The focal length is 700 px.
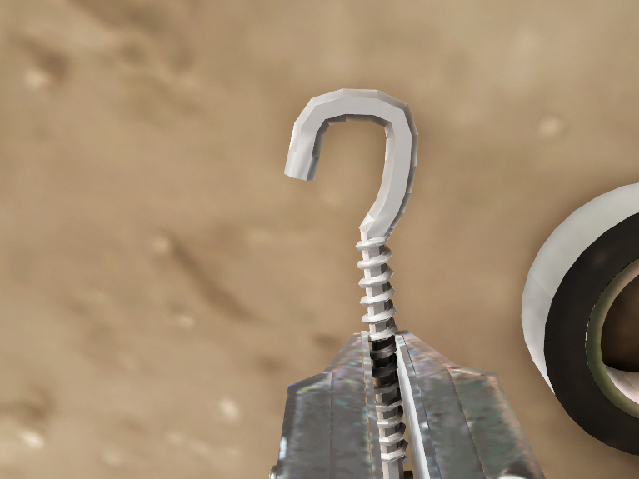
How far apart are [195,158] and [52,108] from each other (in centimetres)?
3.3

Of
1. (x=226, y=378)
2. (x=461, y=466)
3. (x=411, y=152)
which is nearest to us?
(x=461, y=466)

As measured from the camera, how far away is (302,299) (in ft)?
0.536

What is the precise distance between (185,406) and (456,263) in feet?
0.245

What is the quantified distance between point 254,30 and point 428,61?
3.7cm

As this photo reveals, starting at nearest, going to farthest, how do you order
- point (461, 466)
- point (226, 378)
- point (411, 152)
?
1. point (461, 466)
2. point (411, 152)
3. point (226, 378)

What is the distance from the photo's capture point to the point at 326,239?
0.159 m

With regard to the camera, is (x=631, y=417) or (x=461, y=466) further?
(x=631, y=417)

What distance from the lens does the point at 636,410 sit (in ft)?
0.487

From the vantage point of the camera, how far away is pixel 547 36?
147 millimetres

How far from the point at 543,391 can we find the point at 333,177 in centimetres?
7.3

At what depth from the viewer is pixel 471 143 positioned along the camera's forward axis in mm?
153

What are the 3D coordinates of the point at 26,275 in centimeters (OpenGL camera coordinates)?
(-6.9, -0.8, -16.3)

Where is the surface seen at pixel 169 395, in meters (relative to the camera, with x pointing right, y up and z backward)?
(-0.037, -0.038, -0.171)

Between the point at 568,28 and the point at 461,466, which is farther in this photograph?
the point at 568,28

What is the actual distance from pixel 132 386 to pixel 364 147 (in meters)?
0.081

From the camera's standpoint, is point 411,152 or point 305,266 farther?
point 305,266

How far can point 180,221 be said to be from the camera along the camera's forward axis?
159 mm

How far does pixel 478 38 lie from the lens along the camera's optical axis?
147 mm

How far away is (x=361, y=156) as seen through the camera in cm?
15.4

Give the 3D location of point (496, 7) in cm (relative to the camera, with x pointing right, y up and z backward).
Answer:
(3.7, 4.8, -14.5)

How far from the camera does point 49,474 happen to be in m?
0.178

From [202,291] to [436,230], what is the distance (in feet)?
0.183
